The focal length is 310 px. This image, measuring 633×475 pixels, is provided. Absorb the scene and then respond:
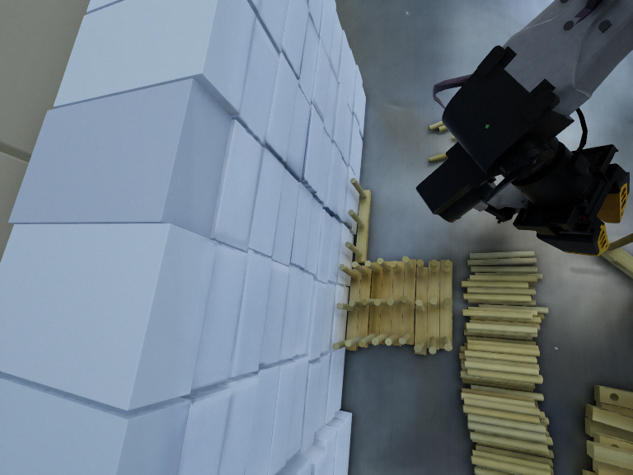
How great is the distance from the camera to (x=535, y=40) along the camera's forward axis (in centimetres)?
21.1

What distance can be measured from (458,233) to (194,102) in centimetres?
44.3

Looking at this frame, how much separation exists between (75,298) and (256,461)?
0.629 feet

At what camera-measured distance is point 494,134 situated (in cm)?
23.7

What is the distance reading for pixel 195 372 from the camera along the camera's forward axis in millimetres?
190

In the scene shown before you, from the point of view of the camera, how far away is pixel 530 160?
23.3cm

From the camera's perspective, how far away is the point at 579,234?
0.331 meters

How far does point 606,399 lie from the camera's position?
1.236ft

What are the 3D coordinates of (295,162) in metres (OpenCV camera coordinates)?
(-0.022, -0.079, 0.321)

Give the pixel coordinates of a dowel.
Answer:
[482, 397]

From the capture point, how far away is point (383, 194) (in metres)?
0.562

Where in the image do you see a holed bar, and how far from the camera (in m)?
(607,454), 0.340 m

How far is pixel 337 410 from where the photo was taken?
476 mm

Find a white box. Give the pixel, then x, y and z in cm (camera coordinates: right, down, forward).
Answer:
[155, 162], at (-9.6, -4.5, 18.2)

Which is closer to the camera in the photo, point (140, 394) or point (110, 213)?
point (140, 394)

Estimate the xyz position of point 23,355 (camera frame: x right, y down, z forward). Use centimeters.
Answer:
(-17.0, 6.9, 17.8)

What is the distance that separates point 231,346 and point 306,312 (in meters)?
0.156

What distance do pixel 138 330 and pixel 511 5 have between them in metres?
0.776

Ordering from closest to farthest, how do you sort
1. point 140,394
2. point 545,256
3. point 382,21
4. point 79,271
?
point 140,394
point 79,271
point 545,256
point 382,21

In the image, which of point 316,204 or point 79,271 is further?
point 316,204
